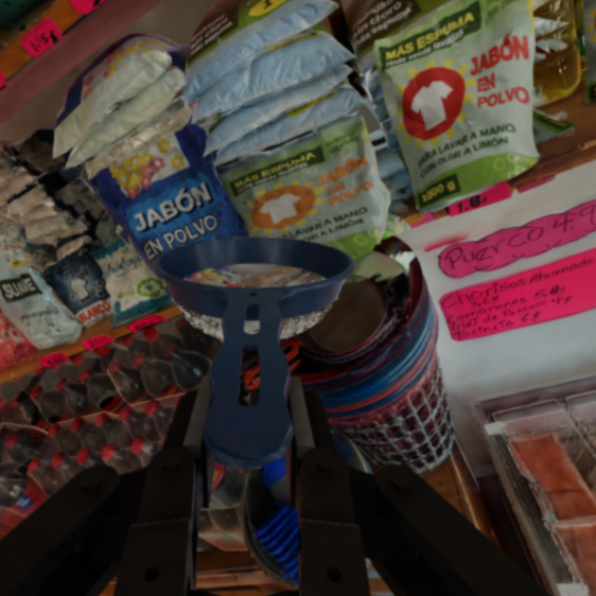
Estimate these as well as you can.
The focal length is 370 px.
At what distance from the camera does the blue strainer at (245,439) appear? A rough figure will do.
10 cm
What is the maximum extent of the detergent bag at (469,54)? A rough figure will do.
19 cm
